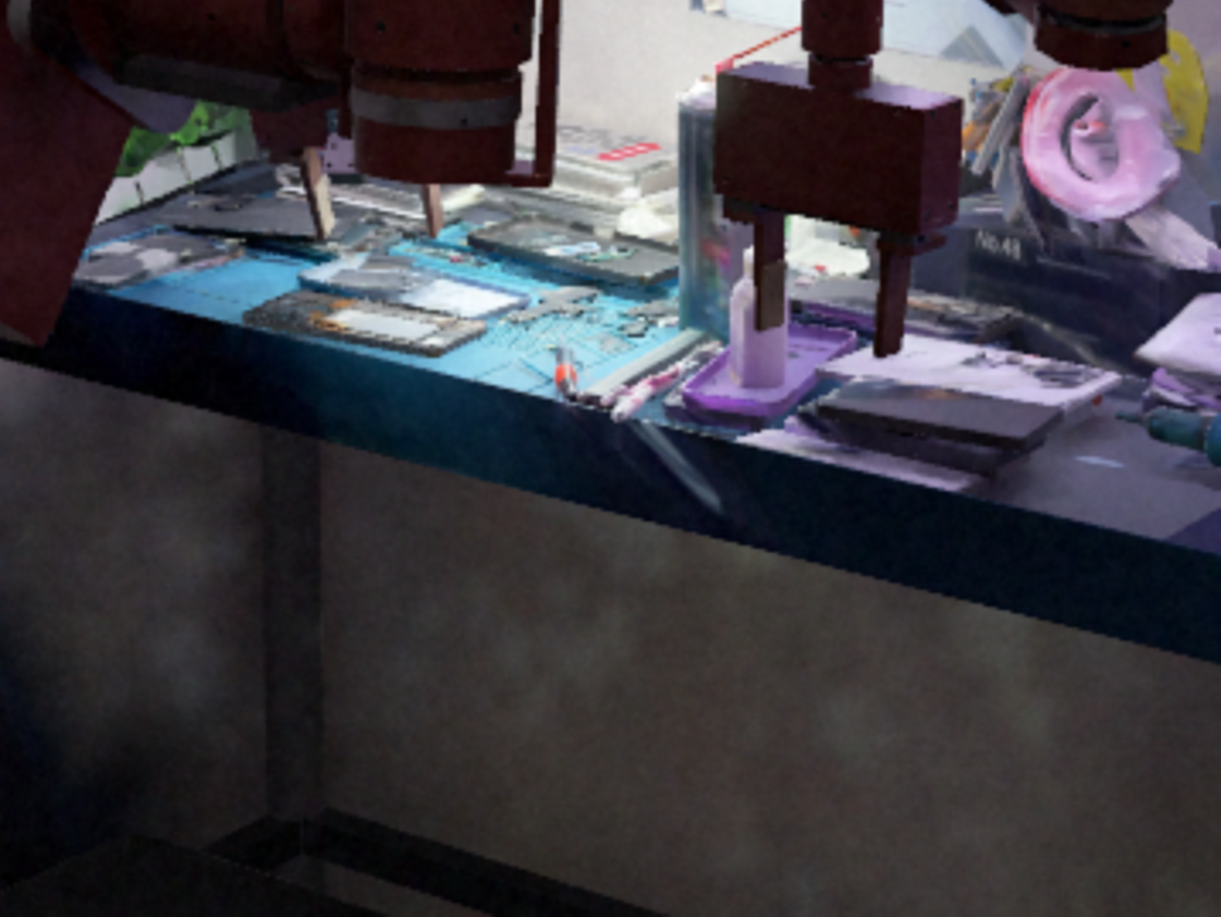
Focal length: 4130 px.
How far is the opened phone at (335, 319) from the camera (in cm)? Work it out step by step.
Actual span: about 16.1 cm
Edge pixels: (253, 307), (476, 340)
Apparent span = sqrt((476 - 253)^2 + (340 - 307)^2) = 225 px
Distance from the camera = focal length * actual span / apparent span = 4130 * 16.1 / 225 = 295.5 cm
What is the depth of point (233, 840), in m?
3.452
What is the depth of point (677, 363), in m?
2.737
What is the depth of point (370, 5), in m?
2.082
